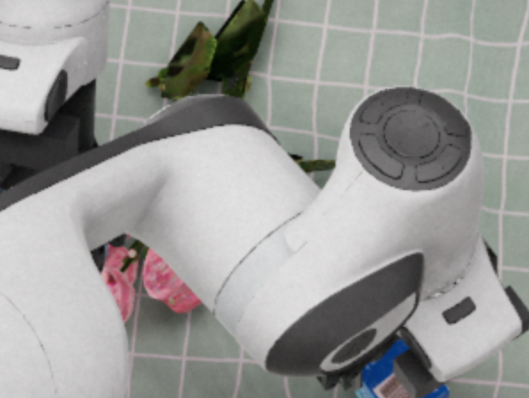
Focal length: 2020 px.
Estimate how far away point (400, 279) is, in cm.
115.0
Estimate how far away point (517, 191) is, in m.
1.612
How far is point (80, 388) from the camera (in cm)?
94.6
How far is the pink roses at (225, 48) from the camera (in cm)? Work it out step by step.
Actual span ≈ 5.5 cm
Endpoints: (197, 24), (250, 70)
Span in pixels = √((250 − 197)² + (70 − 24)²) = 70 px
Depth = focal length × actual span ÷ span in pixels = 2020 × 5.5 ÷ 70 = 158.7 cm
